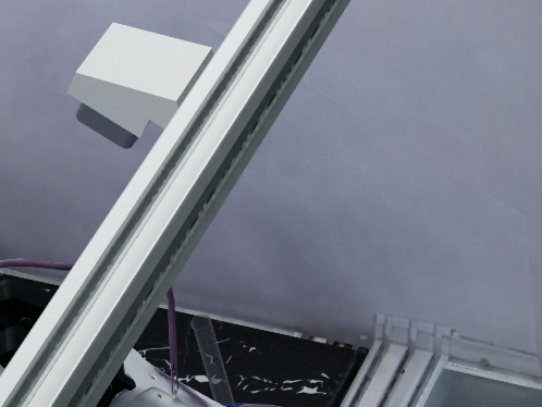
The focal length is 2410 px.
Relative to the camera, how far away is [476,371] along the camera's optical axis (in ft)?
8.431

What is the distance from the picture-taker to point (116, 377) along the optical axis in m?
2.188

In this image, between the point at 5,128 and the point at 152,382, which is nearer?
the point at 152,382

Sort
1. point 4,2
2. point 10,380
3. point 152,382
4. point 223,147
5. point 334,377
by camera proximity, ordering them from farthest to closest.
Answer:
point 334,377 > point 4,2 > point 152,382 > point 223,147 > point 10,380

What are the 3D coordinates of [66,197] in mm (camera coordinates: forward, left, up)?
(2653, 225, 7)

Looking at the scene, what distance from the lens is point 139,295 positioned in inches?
54.33

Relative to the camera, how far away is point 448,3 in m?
2.211

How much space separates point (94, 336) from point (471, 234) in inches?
45.17

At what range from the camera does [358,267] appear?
2.539 metres

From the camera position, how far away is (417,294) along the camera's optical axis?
2.534 meters

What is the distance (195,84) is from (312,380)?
1.170m

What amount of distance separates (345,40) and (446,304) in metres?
0.375

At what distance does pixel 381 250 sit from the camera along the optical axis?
2.502 m

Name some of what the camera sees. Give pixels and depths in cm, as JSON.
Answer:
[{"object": "clear graduated cylinder", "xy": [202, 320], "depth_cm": 247.3}]

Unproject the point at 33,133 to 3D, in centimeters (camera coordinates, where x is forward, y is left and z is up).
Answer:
(258.5, 25.6, 7.5)

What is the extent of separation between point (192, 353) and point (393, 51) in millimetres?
532

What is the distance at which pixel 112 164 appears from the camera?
8.424ft

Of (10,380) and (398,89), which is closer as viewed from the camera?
(10,380)
